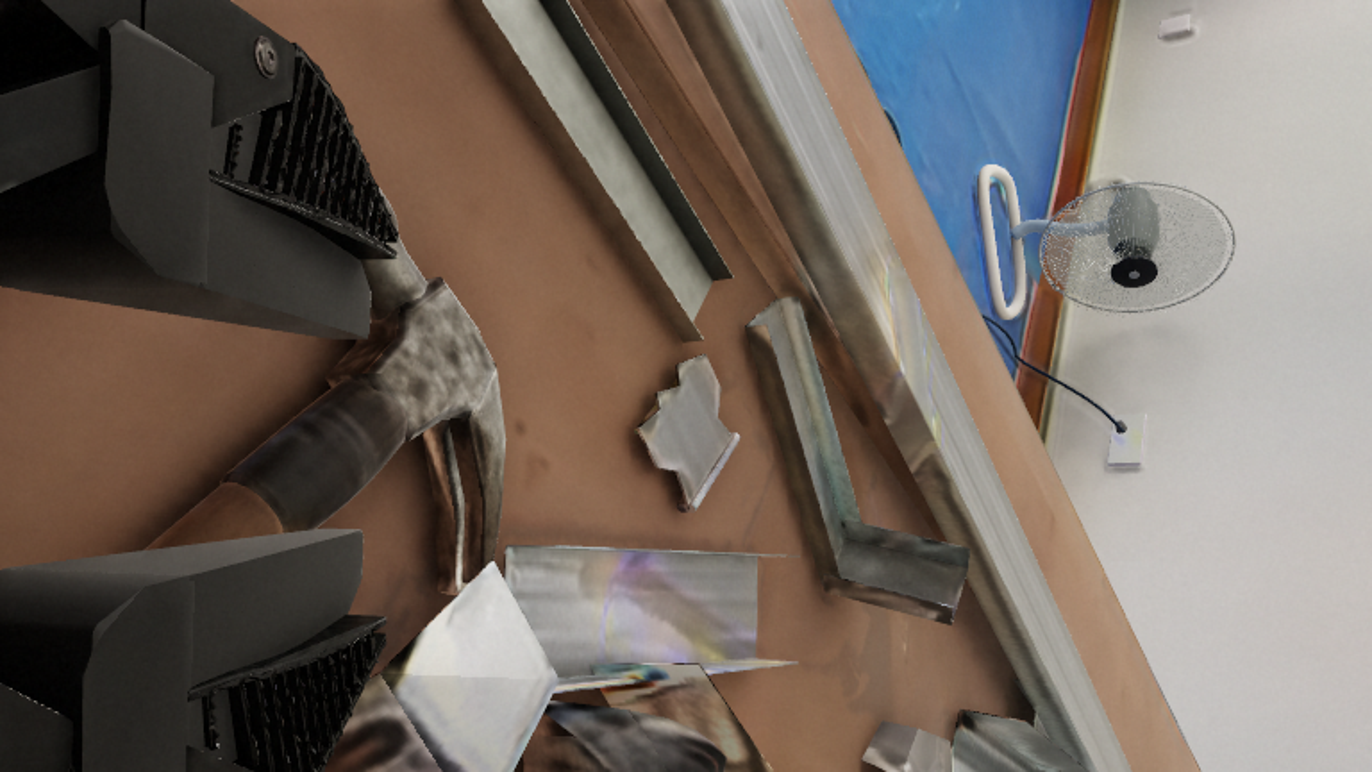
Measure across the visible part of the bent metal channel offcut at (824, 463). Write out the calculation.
Physical size ≈ 14.1 cm
Opposite edges: (752, 357), (930, 619)
Apparent size = √((930 − 752)² + (619 − 357)²) = 317 px
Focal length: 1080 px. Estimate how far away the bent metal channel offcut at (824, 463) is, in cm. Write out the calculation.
Distance from the camera = focal length × physical size ÷ apparent size = 1080 × 14.1 ÷ 317 = 48.0 cm
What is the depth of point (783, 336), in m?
0.487
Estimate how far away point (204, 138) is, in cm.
13.1
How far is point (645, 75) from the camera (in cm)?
40.4
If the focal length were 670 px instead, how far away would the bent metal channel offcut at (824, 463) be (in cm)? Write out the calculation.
Distance from the camera = focal length × physical size ÷ apparent size = 670 × 14.1 ÷ 317 = 29.8 cm
